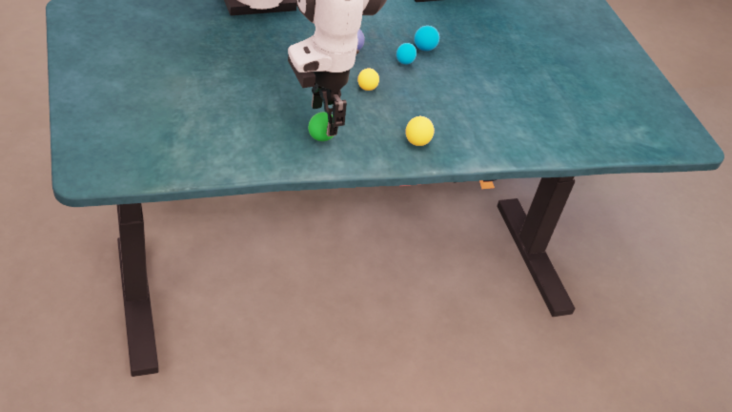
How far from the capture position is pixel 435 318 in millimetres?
2513

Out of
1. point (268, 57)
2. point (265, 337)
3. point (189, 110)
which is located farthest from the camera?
point (265, 337)

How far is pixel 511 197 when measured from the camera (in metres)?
2.912

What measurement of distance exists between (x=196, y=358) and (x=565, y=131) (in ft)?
3.642

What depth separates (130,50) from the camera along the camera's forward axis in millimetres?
2015

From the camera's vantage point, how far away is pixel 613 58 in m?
2.272

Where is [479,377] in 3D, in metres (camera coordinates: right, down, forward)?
(0.311, 0.467, 2.392)

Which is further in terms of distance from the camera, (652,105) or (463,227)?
(463,227)

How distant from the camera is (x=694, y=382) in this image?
8.140ft

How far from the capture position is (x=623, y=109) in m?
2.124

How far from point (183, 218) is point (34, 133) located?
604 millimetres

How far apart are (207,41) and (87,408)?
0.947 m

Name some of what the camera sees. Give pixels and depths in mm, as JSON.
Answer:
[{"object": "large yellow ball", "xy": [420, 134], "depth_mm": 1881}]

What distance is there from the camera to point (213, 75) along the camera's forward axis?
78.44 inches

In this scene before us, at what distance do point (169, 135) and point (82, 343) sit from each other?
757mm

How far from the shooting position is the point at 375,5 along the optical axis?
1.738 meters

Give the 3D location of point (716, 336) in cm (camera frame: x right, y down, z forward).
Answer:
(104.6, 38.8, 261.4)

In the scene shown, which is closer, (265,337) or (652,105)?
(652,105)
